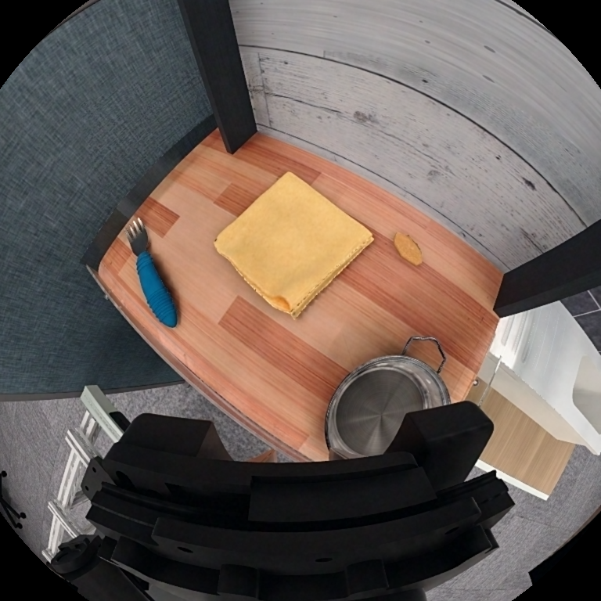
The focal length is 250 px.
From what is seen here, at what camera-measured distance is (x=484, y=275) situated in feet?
0.683

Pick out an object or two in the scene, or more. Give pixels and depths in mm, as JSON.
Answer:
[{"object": "yellow cloth", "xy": [286, 243], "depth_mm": 214}, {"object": "utensil", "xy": [169, 319], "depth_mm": 203}]

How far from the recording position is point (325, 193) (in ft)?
0.765

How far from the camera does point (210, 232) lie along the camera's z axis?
22.9 centimetres

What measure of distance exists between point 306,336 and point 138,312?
0.167m

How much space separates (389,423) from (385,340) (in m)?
0.071

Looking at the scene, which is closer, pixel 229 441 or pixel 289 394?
pixel 289 394

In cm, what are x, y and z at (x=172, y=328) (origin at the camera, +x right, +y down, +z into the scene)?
(-11.7, 2.5, 21.0)

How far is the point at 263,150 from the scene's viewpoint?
0.823 feet

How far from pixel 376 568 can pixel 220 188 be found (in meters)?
0.288

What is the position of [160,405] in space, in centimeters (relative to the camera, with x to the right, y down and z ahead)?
(-50.4, 37.9, 76.3)

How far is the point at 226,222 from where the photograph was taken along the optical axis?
9.09 inches

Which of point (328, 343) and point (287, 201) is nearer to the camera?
point (328, 343)

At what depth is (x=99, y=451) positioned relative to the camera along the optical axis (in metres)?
0.716

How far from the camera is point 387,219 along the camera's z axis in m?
0.224

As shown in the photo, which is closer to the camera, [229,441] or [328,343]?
[328,343]

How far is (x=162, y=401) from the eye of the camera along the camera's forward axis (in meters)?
0.766

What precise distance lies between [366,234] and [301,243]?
0.189ft
